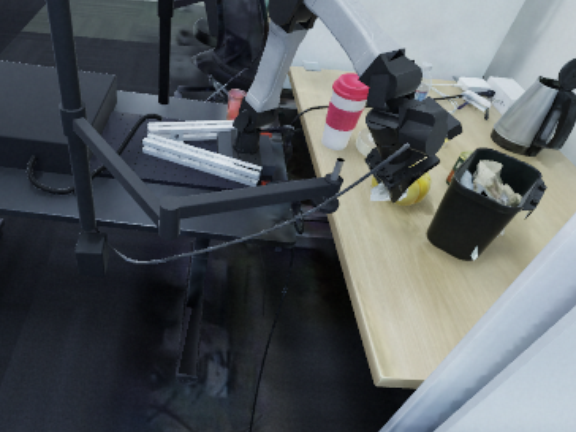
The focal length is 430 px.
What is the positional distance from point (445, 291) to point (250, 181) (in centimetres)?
46.7

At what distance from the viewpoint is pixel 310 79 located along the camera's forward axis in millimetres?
1509

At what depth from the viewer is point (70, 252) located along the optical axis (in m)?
1.657

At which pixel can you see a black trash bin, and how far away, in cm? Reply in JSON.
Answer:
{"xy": [466, 220], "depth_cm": 90.6}

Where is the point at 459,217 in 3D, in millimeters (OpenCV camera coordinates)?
(314, 3, 910)

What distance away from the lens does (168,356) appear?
56.63 inches

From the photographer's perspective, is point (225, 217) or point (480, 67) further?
point (480, 67)

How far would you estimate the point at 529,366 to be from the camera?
0.549 meters

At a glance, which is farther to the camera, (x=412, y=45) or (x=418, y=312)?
(x=412, y=45)

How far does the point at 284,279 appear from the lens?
5.992ft

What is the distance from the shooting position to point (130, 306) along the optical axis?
1545mm

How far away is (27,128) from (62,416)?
2.890 ft

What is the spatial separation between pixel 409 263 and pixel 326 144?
415 mm

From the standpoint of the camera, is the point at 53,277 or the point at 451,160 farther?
the point at 53,277

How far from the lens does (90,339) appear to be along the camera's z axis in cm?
140.7

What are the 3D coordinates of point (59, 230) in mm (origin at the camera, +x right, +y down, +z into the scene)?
(-1006, 61, 1729)

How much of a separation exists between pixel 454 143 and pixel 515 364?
902 millimetres

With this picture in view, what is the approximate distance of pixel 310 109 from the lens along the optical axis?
1308 millimetres
